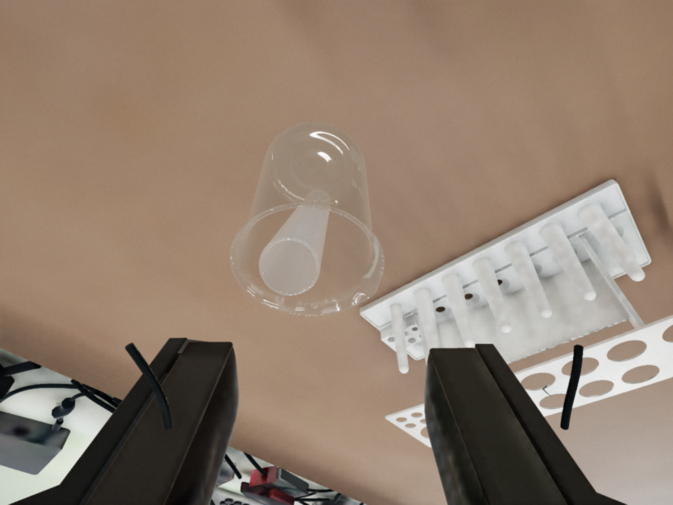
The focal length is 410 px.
side-to-side offset of the white test tube rack at (549, 299) from fingertips
Give it in centimeters. Leave out the unit. Count right as positive. -> 18
For the fingers to point straight at pixel (539, 160), how much horizontal and vertical travel is needed? Give it in centimeters. Leave out the unit. Count right and up as positive. -> 14, 3
find the forward offset of the white test tube rack at (549, 299) from the fingertips along the gripper's pointing direction
Give it in centimeters. Leave out the unit. -> 21
Identify the one nearer the gripper fingertips: the translucent test tube at (294, 258) or pixel (568, 171). -> translucent test tube at (294, 258)
